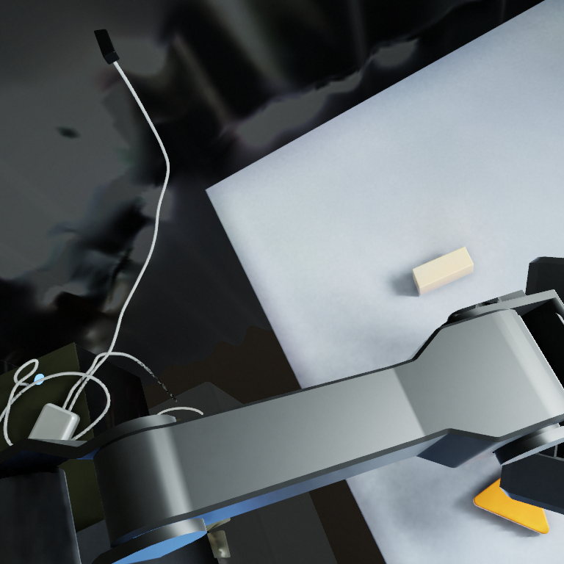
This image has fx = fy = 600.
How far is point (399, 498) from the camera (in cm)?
54.9
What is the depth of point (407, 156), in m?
0.685
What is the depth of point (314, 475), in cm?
25.0
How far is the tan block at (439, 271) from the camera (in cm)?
59.0
